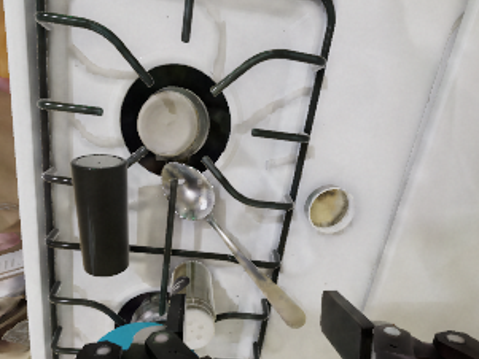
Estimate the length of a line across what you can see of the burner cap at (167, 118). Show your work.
Real size ≈ 6.3 cm
Edge pixels: (148, 99), (198, 149)
Size in pixels = sqrt((198 - 148)^2 + (149 - 99)^2) = 71 px
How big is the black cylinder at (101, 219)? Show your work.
Real size ≈ 9.5 cm
Edge pixels: (97, 154), (106, 276)
Size in pixels = sqrt((106 - 97)^2 + (276 - 154)^2) = 122 px
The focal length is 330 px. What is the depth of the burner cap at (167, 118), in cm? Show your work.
Distance = focal length * real size / size in pixels = 330 * 6.3 / 71 = 29.3 cm
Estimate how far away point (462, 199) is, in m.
0.299
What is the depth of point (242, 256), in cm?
29.5
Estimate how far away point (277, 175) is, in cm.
31.6
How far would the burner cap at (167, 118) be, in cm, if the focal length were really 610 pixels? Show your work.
Distance = focal length * real size / size in pixels = 610 * 6.3 / 71 = 54.1 cm
